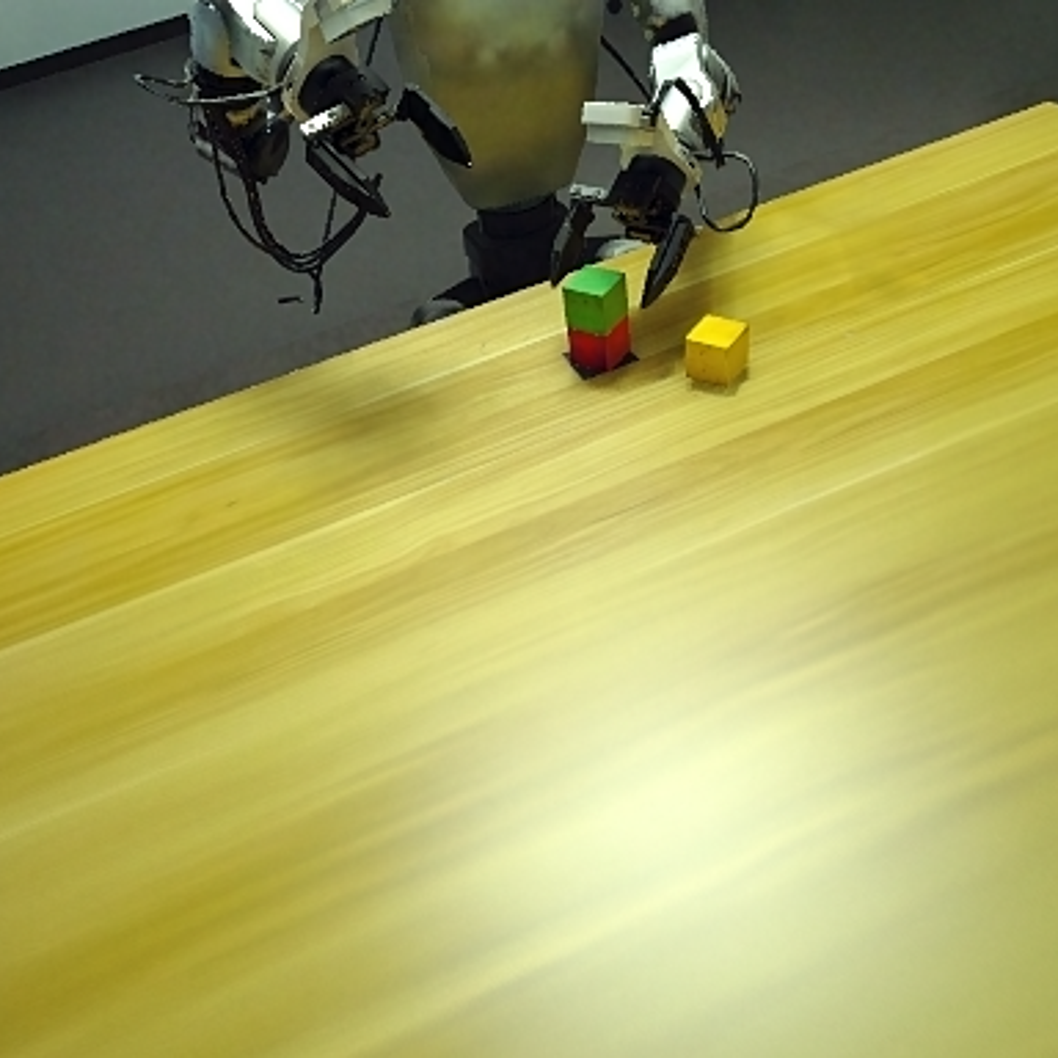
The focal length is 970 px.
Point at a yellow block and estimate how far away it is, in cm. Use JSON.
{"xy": [728, 348], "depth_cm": 78.1}
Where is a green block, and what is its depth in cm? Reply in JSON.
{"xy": [602, 301], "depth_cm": 79.6}
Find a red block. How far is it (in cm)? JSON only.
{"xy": [585, 351], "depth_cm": 84.9}
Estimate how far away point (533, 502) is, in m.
0.75
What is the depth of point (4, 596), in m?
0.78
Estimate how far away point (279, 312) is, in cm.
260.5
